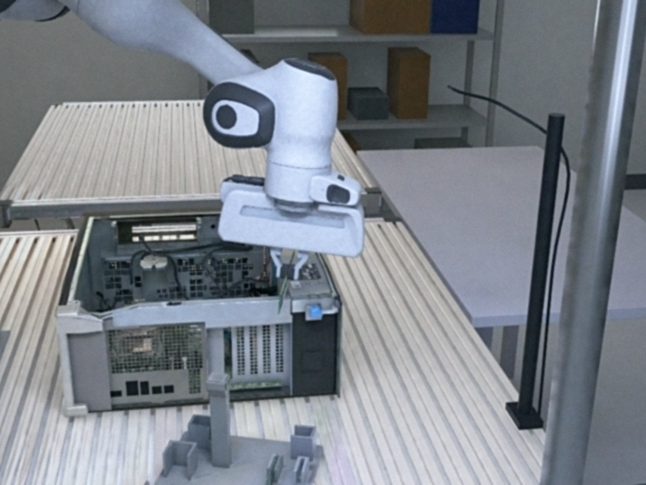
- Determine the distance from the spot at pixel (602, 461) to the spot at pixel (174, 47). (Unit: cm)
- 197 centimeters.
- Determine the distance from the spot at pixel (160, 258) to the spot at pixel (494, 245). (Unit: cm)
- 80 centimeters.
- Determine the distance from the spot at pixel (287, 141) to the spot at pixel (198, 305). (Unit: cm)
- 31 centimeters.
